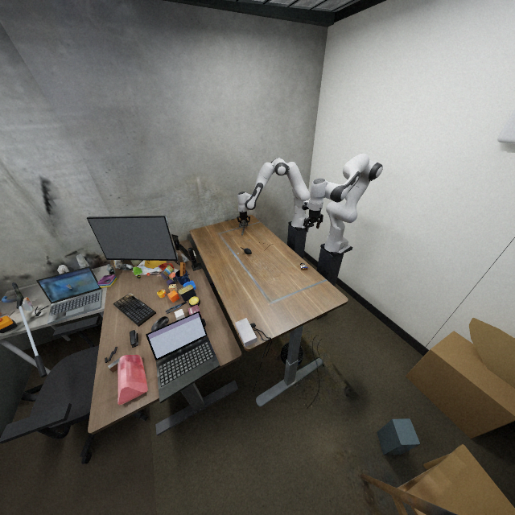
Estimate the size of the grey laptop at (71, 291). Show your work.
Real size ≈ 34.7 cm
Opposite edges: (66, 272), (77, 315)
Size in the image = √((77 - 66)² + (315 - 272)²) = 44 px
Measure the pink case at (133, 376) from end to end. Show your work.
Real size ≈ 20.7 cm
Opposite edges: (133, 355), (133, 398)
Size in the image = 398 - 355 = 43 px
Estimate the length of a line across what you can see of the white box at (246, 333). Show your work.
Real size ≈ 14.5 cm
Opposite edges: (240, 320), (251, 344)
Size in the image = √((251 - 240)² + (344 - 320)²) = 26 px
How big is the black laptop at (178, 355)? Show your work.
Real size ≈ 33.3 cm
Opposite edges: (167, 325), (190, 385)
Size in the image = √((190 - 167)² + (385 - 325)²) = 64 px
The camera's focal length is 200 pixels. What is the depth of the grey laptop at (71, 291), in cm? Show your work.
Depth = focal length · real size / size in the image = 200 · 34.7 / 44 = 157.7 cm
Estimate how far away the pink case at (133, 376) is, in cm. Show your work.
Depth = focal length · real size / size in the image = 200 · 20.7 / 43 = 96.3 cm
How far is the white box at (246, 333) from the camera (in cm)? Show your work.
Depth = focal length · real size / size in the image = 200 · 14.5 / 26 = 111.5 cm
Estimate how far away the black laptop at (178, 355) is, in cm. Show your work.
Depth = focal length · real size / size in the image = 200 · 33.3 / 64 = 104.1 cm
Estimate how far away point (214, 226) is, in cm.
216.7
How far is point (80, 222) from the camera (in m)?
1.673
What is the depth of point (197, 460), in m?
1.356
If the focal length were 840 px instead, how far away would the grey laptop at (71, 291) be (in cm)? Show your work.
Depth = focal length · real size / size in the image = 840 · 34.7 / 44 = 662.5 cm
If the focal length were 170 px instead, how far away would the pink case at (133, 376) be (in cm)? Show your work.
Depth = focal length · real size / size in the image = 170 · 20.7 / 43 = 81.8 cm
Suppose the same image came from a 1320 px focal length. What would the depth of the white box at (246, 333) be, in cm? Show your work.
Depth = focal length · real size / size in the image = 1320 · 14.5 / 26 = 736.2 cm
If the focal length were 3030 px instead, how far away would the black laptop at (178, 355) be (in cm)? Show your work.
Depth = focal length · real size / size in the image = 3030 · 33.3 / 64 = 1576.5 cm
